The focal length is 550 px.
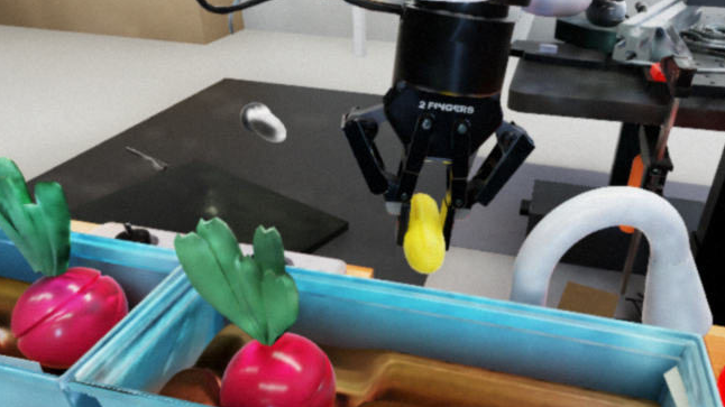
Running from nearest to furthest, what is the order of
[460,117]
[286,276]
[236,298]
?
1. [286,276]
2. [236,298]
3. [460,117]

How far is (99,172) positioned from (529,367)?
6.909 feet

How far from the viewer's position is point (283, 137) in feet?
4.041

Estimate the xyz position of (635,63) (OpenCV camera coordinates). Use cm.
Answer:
(30.9, -15.8, 60.4)

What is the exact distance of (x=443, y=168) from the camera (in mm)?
2078

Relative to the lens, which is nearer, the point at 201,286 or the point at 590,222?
the point at 201,286

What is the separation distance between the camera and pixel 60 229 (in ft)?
0.954

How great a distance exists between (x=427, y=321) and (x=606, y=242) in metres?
1.332

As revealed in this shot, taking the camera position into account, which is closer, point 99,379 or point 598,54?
point 99,379

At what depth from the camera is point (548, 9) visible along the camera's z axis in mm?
665

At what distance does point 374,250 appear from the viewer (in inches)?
63.40

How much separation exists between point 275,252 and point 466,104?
209mm

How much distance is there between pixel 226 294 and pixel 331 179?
1.789 metres

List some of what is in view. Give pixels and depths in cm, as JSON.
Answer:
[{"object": "red radish", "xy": [63, 303], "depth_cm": 29.0}, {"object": "yellow corn", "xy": [425, 227], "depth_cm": 40.7}, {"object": "grey faucet", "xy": [554, 236], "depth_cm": 26.3}]

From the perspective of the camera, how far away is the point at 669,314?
29.0 centimetres

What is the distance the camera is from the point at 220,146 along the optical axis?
229.4cm

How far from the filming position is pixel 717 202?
24.47 inches

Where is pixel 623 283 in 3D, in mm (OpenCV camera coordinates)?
(296, 91, 597)
